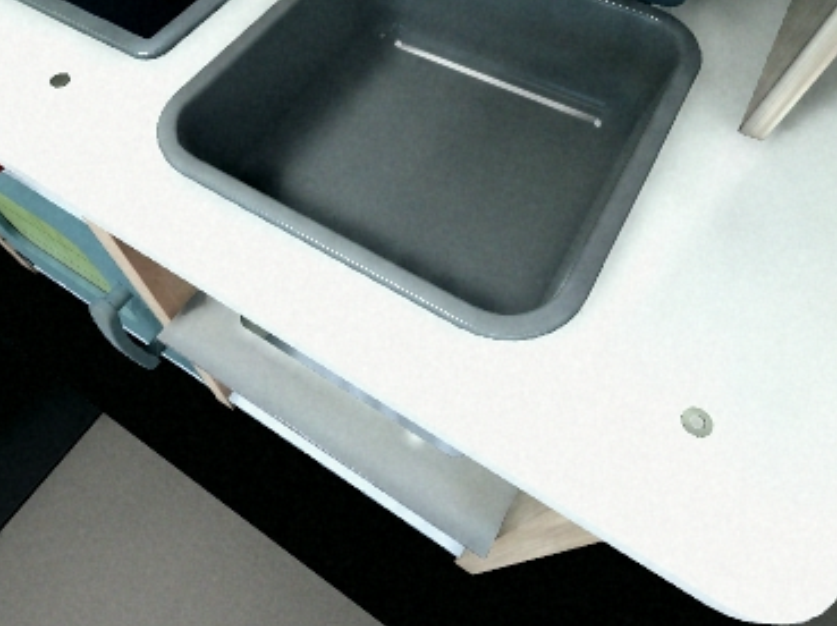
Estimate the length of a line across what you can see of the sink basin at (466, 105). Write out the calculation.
Real span ~ 16.2 cm
Opposite edges: (258, 18), (632, 205)
Span in the image = sqrt((632 - 258)**2 + (205 - 18)**2) = 418 px
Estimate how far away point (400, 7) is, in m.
0.30
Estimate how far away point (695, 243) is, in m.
0.18
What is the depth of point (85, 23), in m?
0.24
